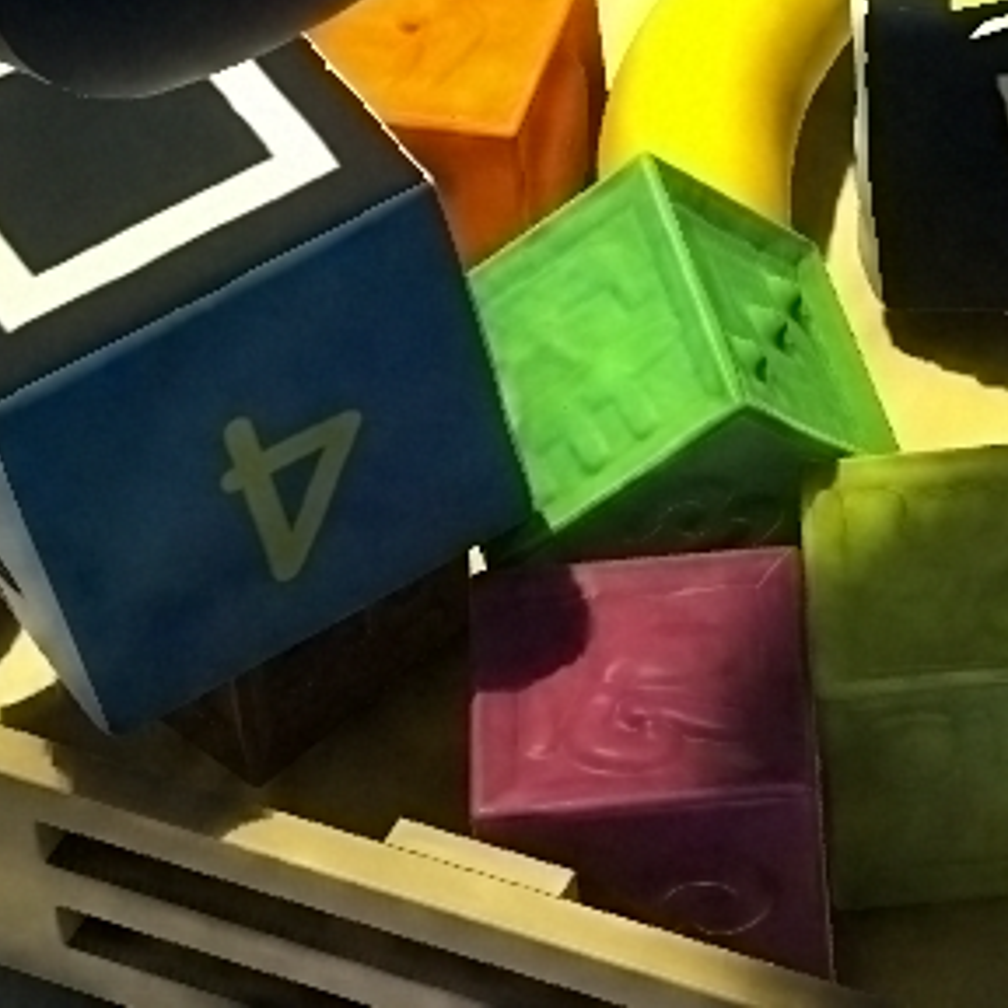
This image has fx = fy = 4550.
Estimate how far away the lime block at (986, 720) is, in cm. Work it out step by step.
Real size ≈ 7.3 cm
Opposite edges: (963, 448), (1002, 895)
Apparent size = √((1002 − 963)² + (895 − 448)²) = 449 px
Distance = focal length × real size / apparent size = 4550 × 7.3 / 449 = 74.0 cm
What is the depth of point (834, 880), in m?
0.739
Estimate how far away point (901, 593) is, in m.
0.729
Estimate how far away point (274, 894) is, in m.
0.699
